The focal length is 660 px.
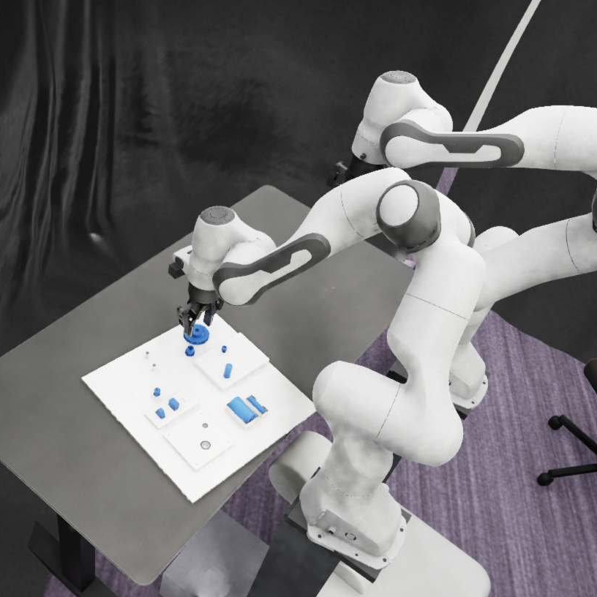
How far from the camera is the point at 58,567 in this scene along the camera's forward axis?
1802mm

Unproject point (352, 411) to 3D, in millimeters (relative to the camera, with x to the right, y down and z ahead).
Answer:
(87, 183, 1067)

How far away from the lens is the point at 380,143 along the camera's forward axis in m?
1.303

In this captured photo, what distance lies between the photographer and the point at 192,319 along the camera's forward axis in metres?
1.500

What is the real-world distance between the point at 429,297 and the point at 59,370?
33.11 inches

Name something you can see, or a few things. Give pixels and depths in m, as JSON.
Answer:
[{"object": "white board", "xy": [205, 432], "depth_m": 1.386}]

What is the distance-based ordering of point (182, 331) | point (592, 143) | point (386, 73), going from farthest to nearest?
1. point (182, 331)
2. point (386, 73)
3. point (592, 143)

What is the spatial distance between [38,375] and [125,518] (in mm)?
394

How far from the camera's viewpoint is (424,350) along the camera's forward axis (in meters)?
1.053

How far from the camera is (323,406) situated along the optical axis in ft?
3.570

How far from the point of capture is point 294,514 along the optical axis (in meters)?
1.298

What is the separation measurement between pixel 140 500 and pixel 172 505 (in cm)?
6.4

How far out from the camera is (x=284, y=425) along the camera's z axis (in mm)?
1459

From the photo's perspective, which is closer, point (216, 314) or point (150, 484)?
point (150, 484)

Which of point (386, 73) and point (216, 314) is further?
point (216, 314)

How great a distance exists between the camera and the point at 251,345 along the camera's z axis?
158.5 centimetres

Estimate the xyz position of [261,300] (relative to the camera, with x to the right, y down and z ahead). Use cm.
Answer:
(-9.7, 0.5, 173.4)

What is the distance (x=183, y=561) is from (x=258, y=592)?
30.5 cm
